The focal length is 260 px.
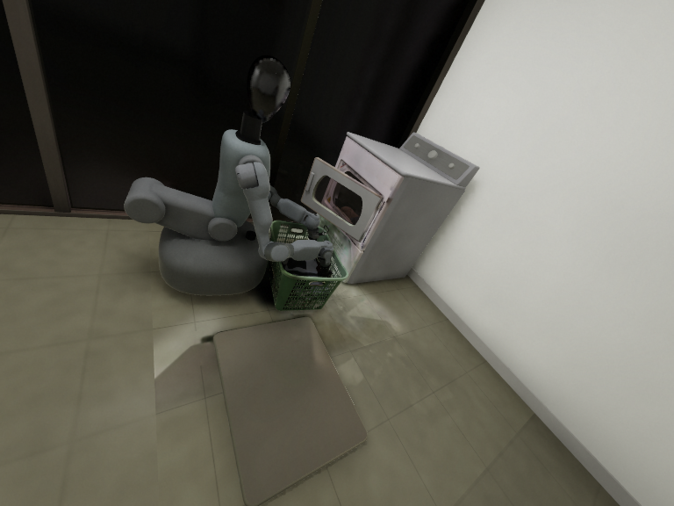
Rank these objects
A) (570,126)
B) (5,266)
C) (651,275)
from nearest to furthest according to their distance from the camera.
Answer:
(5,266) → (651,275) → (570,126)

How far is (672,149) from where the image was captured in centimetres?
121.3

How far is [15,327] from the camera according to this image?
999 mm

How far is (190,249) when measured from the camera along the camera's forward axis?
1.29 meters

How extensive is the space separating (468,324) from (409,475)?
122.2 centimetres

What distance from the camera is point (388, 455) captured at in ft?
3.73

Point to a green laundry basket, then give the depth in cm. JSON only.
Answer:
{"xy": [284, 284], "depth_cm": 139.2}

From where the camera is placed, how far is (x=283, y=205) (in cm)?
163.7

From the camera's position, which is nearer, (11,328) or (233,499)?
(233,499)

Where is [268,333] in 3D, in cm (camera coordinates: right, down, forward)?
(-36.4, 43.0, 137.0)

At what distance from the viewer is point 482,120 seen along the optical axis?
189.3 centimetres

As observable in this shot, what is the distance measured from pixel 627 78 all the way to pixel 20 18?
276.5 centimetres

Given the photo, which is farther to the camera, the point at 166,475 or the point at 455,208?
the point at 455,208

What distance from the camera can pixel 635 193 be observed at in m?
1.31

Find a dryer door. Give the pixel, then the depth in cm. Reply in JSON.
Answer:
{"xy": [333, 199], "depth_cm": 181.9}

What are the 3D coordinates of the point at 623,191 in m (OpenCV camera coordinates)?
(1.500, -0.324, 1.341)

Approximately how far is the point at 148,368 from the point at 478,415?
5.651 ft

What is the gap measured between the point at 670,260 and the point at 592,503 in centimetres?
129.0

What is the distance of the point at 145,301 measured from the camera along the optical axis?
1.27 metres
